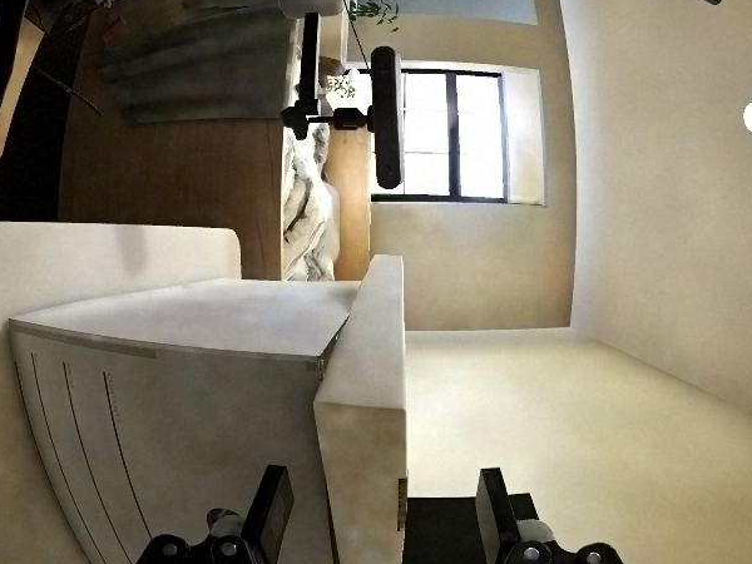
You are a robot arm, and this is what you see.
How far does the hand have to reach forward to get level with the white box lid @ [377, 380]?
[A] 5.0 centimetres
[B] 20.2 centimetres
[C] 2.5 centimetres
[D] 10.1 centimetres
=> A
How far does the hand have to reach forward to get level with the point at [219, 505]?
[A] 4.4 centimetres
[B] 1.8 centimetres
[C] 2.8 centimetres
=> C
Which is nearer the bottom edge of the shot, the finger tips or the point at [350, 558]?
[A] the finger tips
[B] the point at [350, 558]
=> B
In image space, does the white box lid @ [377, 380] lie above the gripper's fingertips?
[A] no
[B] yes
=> B
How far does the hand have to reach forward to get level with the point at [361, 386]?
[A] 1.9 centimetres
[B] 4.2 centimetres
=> B
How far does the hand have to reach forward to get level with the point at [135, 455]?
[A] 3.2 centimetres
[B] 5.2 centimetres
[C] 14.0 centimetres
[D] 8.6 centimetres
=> A
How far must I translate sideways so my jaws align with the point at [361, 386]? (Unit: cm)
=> Left 1.1 centimetres
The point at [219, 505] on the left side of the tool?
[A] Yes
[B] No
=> A
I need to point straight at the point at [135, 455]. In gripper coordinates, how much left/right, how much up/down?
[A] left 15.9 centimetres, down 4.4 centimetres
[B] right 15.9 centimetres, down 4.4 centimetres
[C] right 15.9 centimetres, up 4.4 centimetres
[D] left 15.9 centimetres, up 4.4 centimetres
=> A
